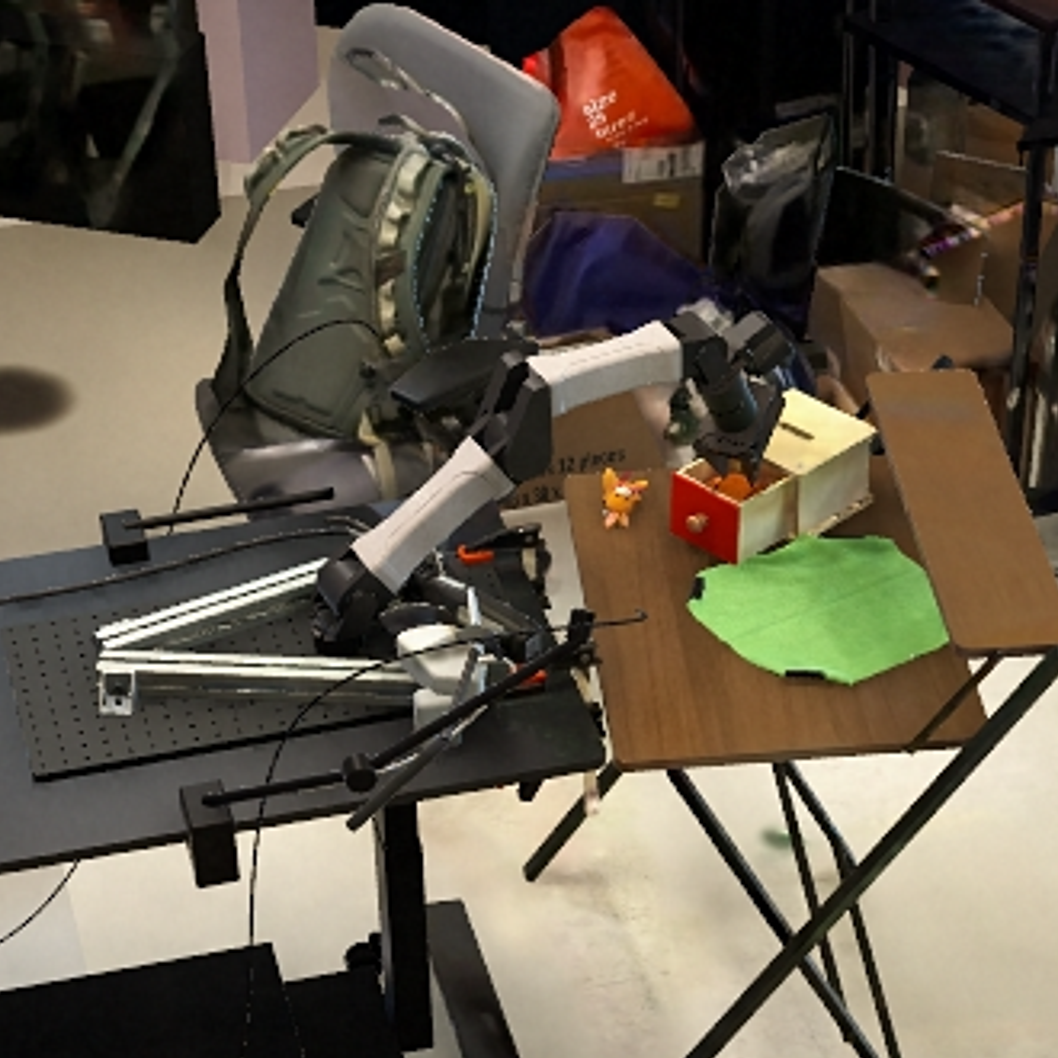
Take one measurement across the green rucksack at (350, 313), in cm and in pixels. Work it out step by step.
Actual size ≈ 48.2 cm
Edges: (330, 438), (382, 119)
Size in the image = √((382 − 330)² + (438 − 119)²) = 323 px
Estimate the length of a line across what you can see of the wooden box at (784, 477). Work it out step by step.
Actual size ≈ 27.4 cm
Edges: (692, 544), (862, 423)
Size in the image = √((862 − 692)² + (544 − 423)²) = 209 px
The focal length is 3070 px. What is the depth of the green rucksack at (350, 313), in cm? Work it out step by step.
Depth = focal length × actual size ÷ size in the image = 3070 × 48.2 ÷ 323 = 458.1 cm
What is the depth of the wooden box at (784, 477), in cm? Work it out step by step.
Depth = focal length × actual size ÷ size in the image = 3070 × 27.4 ÷ 209 = 402.5 cm
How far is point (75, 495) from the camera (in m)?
5.384
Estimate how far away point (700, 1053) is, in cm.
384.7
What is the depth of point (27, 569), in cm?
385.7
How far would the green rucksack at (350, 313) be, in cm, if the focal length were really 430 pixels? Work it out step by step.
Depth = focal length × actual size ÷ size in the image = 430 × 48.2 ÷ 323 = 64.2 cm
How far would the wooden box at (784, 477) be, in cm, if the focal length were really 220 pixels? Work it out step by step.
Depth = focal length × actual size ÷ size in the image = 220 × 27.4 ÷ 209 = 28.8 cm
